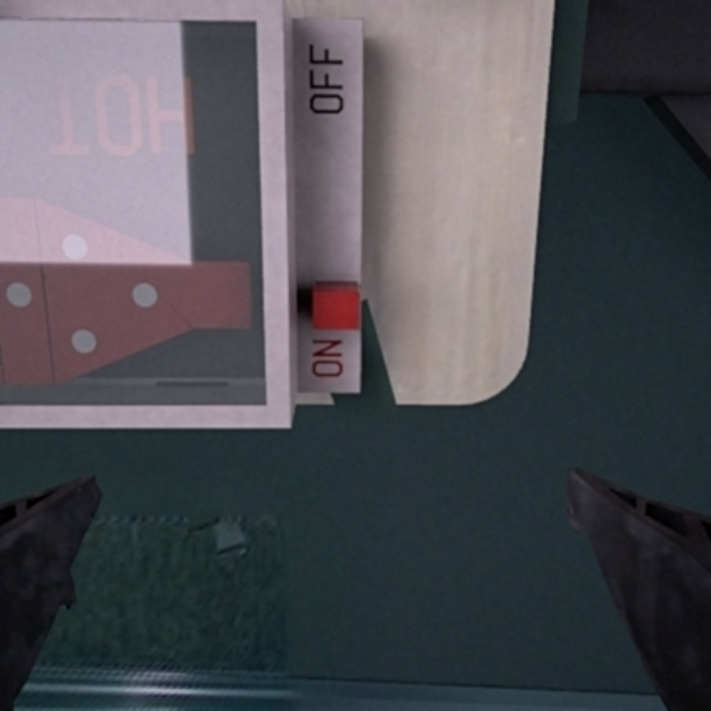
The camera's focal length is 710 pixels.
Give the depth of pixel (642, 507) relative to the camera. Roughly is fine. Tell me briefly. Depth: 0.10 m.
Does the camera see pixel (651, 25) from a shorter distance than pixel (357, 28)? no
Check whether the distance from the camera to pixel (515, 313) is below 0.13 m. no
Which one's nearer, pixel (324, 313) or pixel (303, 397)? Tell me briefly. pixel (324, 313)
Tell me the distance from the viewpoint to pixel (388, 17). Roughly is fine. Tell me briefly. Approximately 0.23 m.
